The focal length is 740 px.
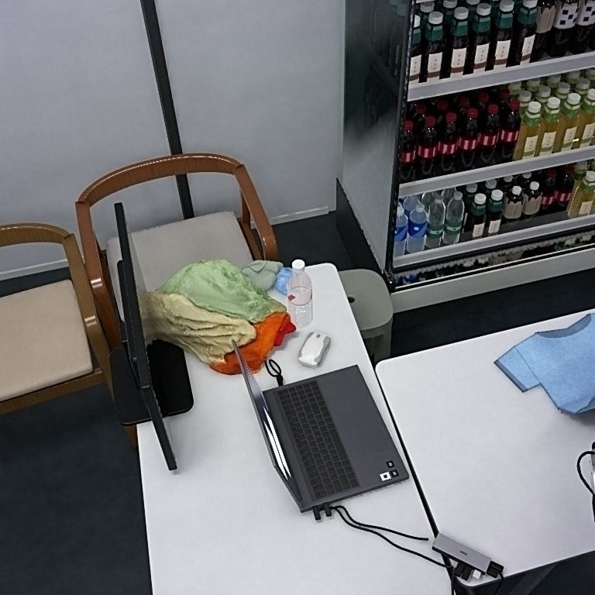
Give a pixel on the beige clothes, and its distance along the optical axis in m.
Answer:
[184,319], 1.833 m

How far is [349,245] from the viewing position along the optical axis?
121.69 inches

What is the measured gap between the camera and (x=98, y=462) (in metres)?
2.55

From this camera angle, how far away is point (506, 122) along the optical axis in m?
2.38

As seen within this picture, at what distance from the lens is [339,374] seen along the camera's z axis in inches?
71.93

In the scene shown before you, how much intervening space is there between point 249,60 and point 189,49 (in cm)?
22.7

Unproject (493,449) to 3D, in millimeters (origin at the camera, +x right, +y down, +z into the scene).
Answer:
(450, 351, 1693)

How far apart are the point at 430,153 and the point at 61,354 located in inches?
52.11

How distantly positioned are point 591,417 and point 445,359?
0.37m

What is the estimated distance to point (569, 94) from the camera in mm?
2399

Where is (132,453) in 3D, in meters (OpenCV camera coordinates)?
(-0.577, 0.545, 2.567)

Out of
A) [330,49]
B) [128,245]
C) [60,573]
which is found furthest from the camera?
[330,49]

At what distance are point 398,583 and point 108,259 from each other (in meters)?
1.53

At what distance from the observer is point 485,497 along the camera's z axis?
63.60 inches

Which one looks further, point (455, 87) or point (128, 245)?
point (455, 87)

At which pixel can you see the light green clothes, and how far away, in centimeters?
[221, 297], 186.9 centimeters

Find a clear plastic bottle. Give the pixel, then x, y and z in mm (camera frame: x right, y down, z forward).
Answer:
(297,280), at (1, -43, 1827)

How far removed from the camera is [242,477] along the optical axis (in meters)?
1.67

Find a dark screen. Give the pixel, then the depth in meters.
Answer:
(137, 372), 1.569 meters

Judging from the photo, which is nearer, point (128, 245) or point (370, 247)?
point (128, 245)

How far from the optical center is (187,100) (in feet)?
9.04
